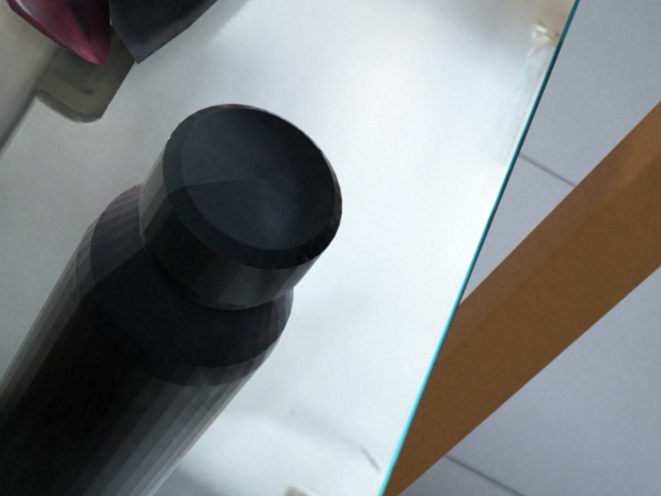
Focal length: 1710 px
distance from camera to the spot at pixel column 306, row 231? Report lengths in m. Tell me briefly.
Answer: Maybe 0.469 m.
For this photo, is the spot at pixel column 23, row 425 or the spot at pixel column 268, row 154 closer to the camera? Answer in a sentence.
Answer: That's the spot at pixel column 268, row 154.
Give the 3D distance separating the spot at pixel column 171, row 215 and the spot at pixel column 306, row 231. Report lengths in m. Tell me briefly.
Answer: Best guess: 0.037 m.
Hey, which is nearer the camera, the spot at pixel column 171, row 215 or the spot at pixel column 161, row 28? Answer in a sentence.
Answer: I'd say the spot at pixel column 171, row 215.
